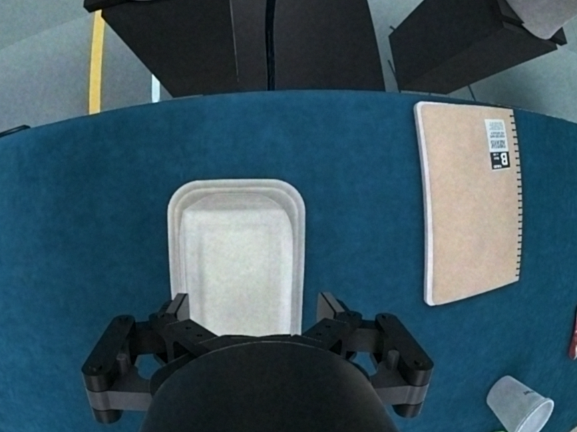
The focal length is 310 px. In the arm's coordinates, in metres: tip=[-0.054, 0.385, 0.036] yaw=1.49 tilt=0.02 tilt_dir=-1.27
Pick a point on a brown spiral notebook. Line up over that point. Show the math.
Brown spiral notebook: pixel (487, 213)
Spot straight below the gripper: (252, 287)
Gap right in the picture ≈ 0.259 m
Gap up in the picture ≈ 0.058 m
Picture right, in the arm's axes = (cos(yaw), sin(yaw)) = (cos(1.49), sin(1.49)) = (0.081, 0.997)
Picture up, in the arm's axes = (-sin(yaw), cos(yaw)) = (-0.997, 0.081)
Move = gap right * picture right + gap up * picture up = 0.259 * (0.081, 0.997) + 0.058 * (-0.997, 0.081) = (-0.037, 0.263) m
Target = tip + move = (-0.054, 0.385) + (-0.037, 0.263) = (-0.091, 0.648) m
Length of the move = sqrt((-0.037)^2 + 0.263^2) = 0.266 m
Already lined up (within 0.02 m)? 0.266 >= 0.02, so no
